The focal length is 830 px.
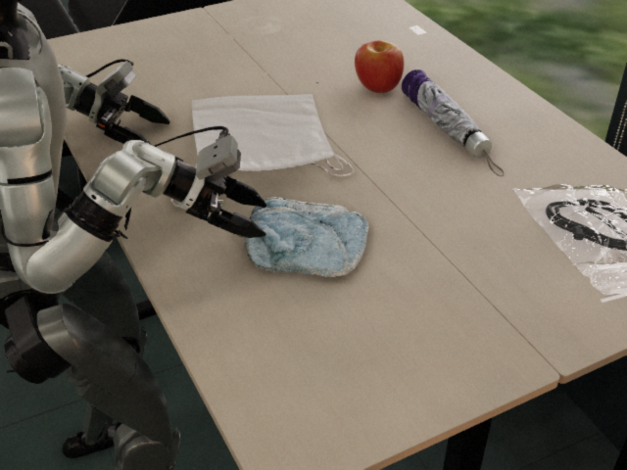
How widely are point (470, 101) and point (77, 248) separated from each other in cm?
78.5

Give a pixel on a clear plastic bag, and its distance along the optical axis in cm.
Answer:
(587, 238), 115.4 cm

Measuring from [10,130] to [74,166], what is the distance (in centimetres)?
173.9

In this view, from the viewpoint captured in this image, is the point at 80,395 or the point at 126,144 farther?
the point at 80,395

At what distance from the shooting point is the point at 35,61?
1.022 m

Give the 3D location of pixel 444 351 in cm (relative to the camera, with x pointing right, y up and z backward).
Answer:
(16.2, -14.4, -102.7)

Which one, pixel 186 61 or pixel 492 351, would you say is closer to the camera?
pixel 492 351

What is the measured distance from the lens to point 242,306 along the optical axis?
108.4cm

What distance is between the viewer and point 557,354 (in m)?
1.023

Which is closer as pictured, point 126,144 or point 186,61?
point 126,144

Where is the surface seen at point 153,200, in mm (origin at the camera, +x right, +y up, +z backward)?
(-243, 53, -1259)

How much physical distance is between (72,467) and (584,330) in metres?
1.190

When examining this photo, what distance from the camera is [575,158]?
4.428 ft

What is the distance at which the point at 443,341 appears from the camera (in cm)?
103.9

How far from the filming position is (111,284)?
1.491m

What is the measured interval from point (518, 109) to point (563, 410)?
793 mm

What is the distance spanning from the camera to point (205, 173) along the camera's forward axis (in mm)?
1049

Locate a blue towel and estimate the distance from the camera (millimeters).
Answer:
(306, 248), 1124 millimeters

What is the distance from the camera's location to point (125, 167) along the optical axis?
1005mm
